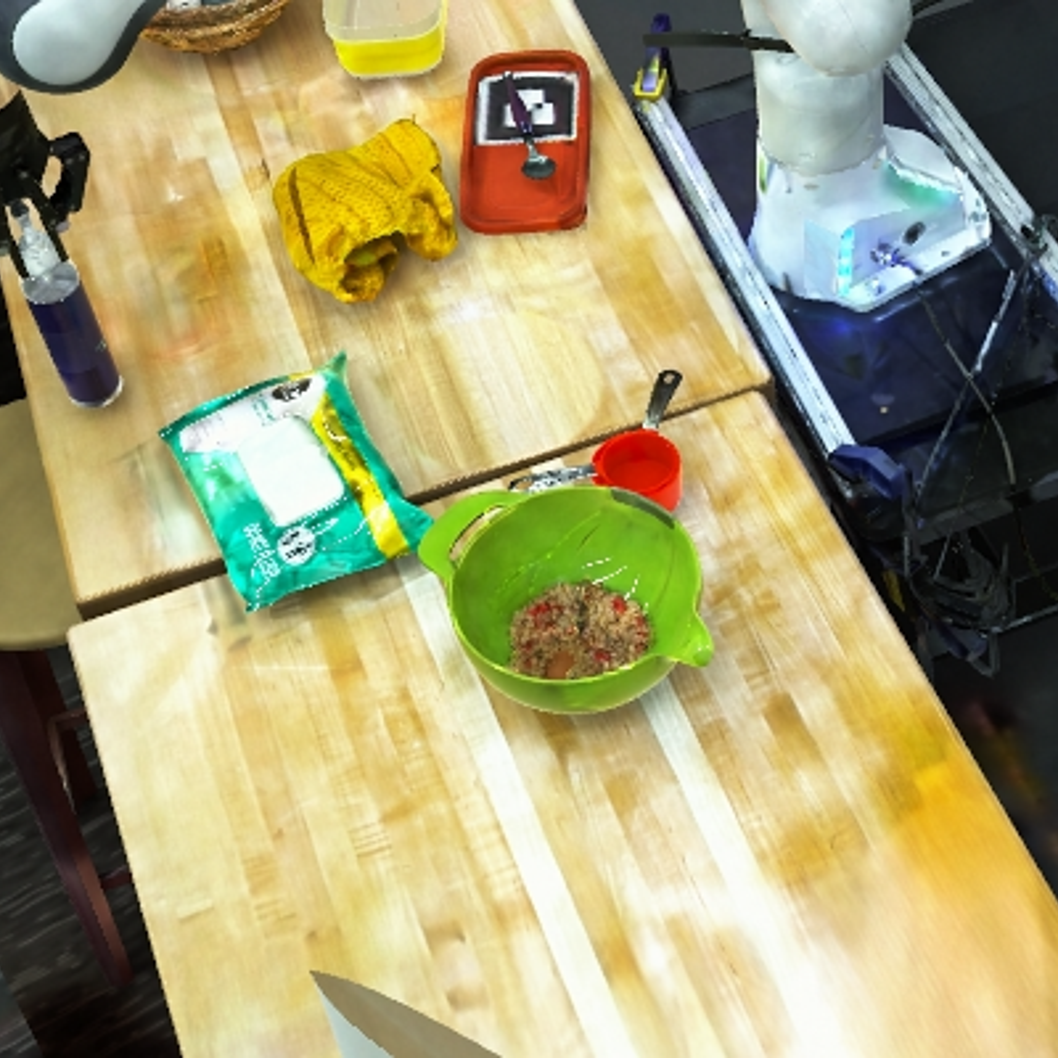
**Question:** Depth-wise, the purple pump bottle seen at [78, 329] or the red tub lid seen at [562, 85]: which comes first?
**Answer:** The purple pump bottle is closer.

**Question:** Depth-wise, the green bowl seen at [646, 572] or the yellow cloth seen at [355, 249]: which comes first?
**Answer:** The green bowl is closer.

**Question:** Measured side to side, is the green bowl seen at [646, 572] larger than 0.3 feet?
**Answer:** yep

